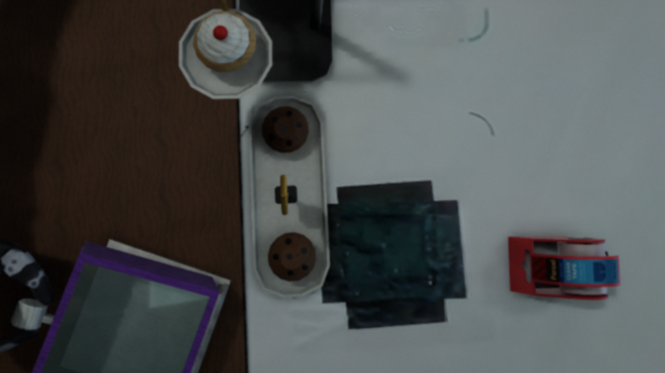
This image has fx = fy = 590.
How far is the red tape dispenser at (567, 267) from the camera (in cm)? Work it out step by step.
Actual span ≈ 10.8 cm
Endpoints: (509, 265), (619, 270)
Span in pixels = √((619 - 509)² + (270 - 265)²) = 110 px
Distance from the camera = focal length × actual span / span in pixels = 590 × 10.8 / 110 = 57.9 cm
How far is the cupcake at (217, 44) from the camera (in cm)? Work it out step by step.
Actual span ≈ 4.7 cm
Endpoints: (195, 52), (253, 31)
Span in pixels = √((253 - 195)² + (52 - 31)²) = 62 px
Distance from the camera = focal length × actual span / span in pixels = 590 × 4.7 / 62 = 44.7 cm
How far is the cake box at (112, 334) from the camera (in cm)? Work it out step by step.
Actual span ≈ 16.7 cm
Endpoints: (17, 302), (201, 364)
Span in pixels = √((201 - 17)² + (364 - 302)²) = 194 px
Distance from the camera = focal length × actual span / span in pixels = 590 × 16.7 / 194 = 50.8 cm
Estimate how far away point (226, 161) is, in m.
0.630
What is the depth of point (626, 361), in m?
0.632
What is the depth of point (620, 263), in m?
0.645
